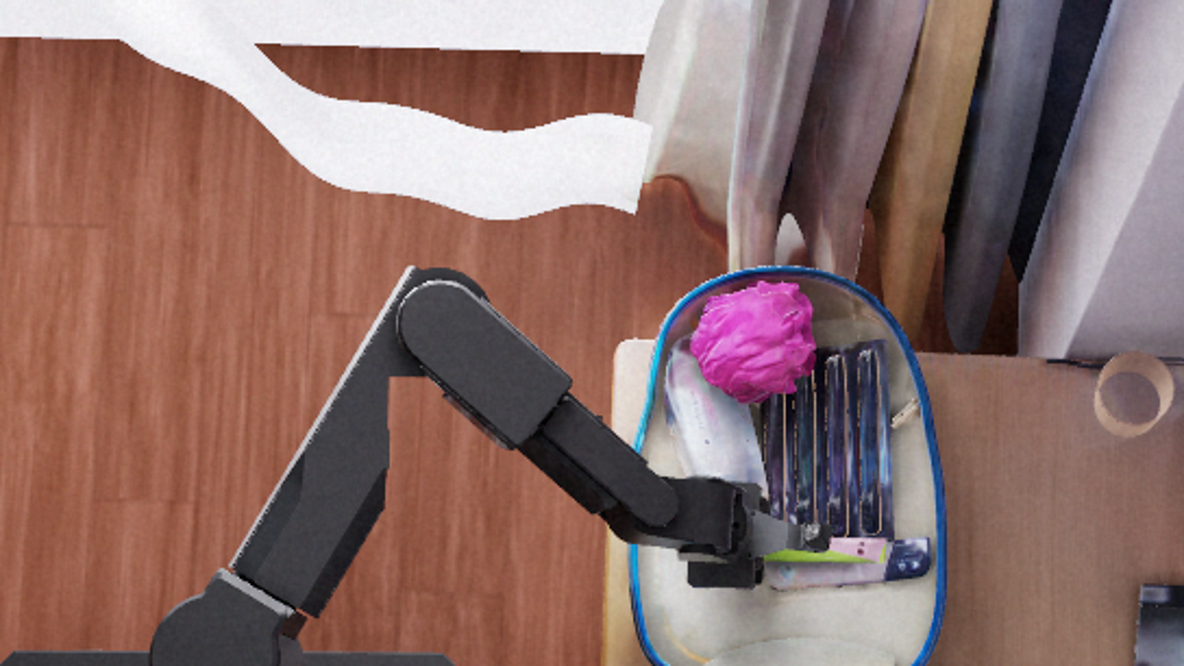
| the pink bath puff width (real) | 12 centimetres. |
| camera range to the clear glass cup | 376 centimetres. |
| the clear glass cup breadth | 9 centimetres. |
| the pink bath puff at (769, 351) to the clear glass cup at (1141, 392) straight line | 38 centimetres. |
